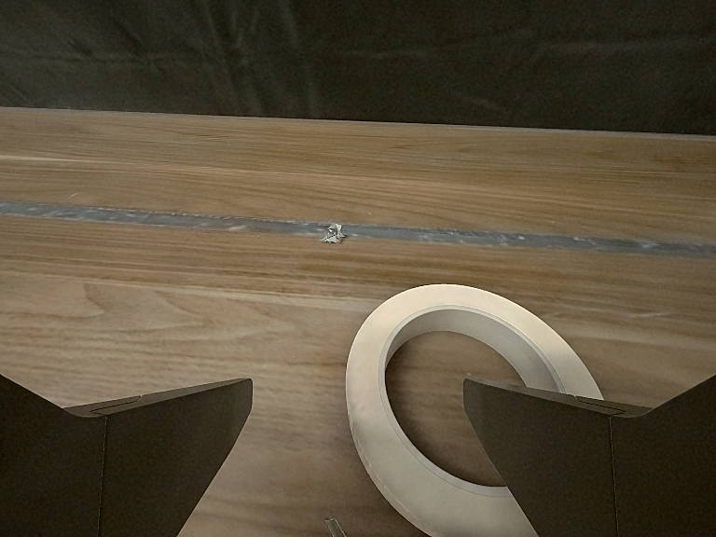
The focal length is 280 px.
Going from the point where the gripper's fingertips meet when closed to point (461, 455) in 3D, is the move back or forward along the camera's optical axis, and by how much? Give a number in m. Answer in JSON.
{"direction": "forward", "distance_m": 0.036}

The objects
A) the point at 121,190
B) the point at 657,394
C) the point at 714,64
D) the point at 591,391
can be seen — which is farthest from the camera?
the point at 714,64

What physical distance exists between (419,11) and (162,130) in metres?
0.383

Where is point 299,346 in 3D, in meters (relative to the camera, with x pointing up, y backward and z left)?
(-0.047, -0.168, 0.036)

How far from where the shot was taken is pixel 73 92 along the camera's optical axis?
1.469 ft

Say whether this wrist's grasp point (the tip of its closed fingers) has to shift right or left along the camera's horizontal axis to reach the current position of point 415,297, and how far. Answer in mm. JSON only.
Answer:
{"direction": "right", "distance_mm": 34}

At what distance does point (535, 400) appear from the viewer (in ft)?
0.194

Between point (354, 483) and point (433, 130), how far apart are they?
1.357 ft

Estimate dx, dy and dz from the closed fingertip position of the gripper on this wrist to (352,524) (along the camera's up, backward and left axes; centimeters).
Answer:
(-6.2, -2.0, 0.2)

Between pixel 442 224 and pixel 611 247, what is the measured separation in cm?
13.5

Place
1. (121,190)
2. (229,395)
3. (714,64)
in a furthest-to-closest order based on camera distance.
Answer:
(714,64) → (121,190) → (229,395)

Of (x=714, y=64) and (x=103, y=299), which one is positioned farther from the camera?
(x=714, y=64)

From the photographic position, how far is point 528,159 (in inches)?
13.06

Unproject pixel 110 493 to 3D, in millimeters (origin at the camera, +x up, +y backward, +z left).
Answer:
(-37, -45, 40)

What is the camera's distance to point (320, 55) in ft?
1.247

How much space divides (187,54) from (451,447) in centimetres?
54.5

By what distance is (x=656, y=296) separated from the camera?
192 mm

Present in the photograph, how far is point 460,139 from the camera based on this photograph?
0.374 m

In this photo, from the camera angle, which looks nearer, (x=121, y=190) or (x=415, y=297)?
(x=415, y=297)

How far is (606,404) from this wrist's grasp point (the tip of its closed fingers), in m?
0.065

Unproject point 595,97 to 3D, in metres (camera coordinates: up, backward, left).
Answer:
(0.242, -0.389, -0.335)

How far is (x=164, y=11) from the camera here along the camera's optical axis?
357 mm

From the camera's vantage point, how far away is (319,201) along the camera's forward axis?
0.274 meters

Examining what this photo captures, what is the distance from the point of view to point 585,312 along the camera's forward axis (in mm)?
183

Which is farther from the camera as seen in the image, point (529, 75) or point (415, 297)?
point (529, 75)

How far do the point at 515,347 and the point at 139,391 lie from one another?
0.207m

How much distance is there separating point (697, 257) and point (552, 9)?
0.326m
